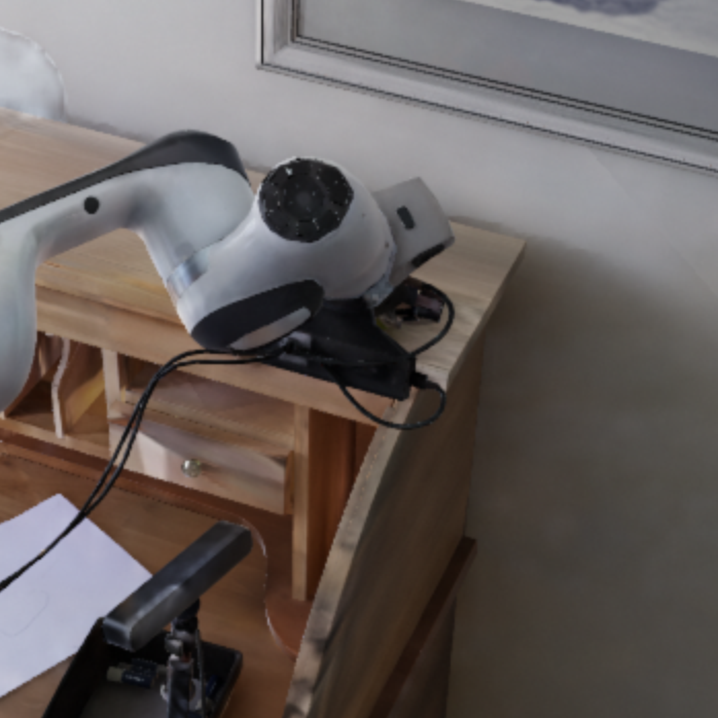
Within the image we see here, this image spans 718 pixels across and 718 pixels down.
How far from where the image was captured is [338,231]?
1.38 metres

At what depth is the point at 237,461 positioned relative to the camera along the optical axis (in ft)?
6.22

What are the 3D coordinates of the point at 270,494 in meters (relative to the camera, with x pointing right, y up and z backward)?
(-0.092, -0.142, -1.908)

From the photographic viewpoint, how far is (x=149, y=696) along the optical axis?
75.58 inches

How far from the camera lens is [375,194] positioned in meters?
1.52

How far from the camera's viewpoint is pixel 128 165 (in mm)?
1437

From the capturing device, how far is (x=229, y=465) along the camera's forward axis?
1905 mm

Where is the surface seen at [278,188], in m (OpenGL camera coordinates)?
(-0.060, 0.127, -1.381)

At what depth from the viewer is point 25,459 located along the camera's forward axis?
2.21 m

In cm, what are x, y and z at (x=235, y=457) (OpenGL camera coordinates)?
(-12.8, -10.2, -189.4)

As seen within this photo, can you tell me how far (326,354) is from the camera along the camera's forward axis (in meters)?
1.53

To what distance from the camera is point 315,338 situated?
5.021ft
